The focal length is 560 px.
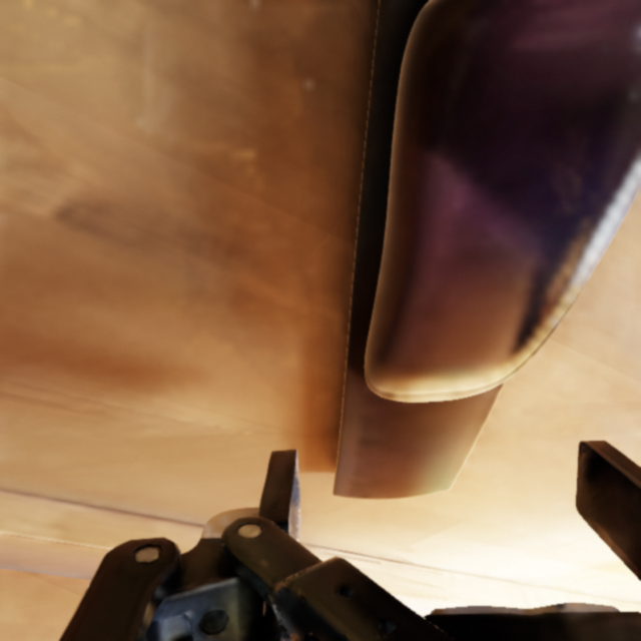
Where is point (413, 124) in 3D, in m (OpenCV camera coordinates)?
(0.013, -0.027, 0.077)

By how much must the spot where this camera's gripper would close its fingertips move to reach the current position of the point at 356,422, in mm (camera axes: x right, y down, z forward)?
(-22, -11, 0)

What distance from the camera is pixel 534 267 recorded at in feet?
0.317

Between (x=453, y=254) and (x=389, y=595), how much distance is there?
5.4 centimetres

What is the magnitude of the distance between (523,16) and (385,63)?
0.026 m

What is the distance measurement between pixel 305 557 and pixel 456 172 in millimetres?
70

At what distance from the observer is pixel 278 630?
4.31 inches

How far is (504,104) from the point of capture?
0.235 ft

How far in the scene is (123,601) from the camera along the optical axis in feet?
0.298

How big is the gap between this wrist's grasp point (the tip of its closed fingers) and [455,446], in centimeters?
1.9

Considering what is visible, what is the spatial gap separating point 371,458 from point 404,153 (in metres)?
0.122

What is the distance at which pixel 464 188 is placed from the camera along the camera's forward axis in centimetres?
8.2

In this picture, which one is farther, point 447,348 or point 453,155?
point 447,348

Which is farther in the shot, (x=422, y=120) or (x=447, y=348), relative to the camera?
(x=447, y=348)

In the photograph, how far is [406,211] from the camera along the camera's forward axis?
0.089 meters

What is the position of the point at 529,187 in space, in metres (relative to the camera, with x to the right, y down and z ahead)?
(0.031, -0.019, 0.082)

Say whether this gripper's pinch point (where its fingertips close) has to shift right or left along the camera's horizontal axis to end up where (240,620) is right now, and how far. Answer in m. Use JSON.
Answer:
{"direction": "left", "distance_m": 0.047}

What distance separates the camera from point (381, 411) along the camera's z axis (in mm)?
160

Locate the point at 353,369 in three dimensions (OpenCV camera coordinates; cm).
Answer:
(0.9, 1.3, 14.6)

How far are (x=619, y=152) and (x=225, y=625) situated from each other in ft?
0.340

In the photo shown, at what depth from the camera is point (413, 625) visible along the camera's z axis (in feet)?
0.253

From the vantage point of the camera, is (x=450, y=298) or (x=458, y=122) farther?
(x=450, y=298)

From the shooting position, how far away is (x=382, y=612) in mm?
80

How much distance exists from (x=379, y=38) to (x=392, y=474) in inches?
5.71
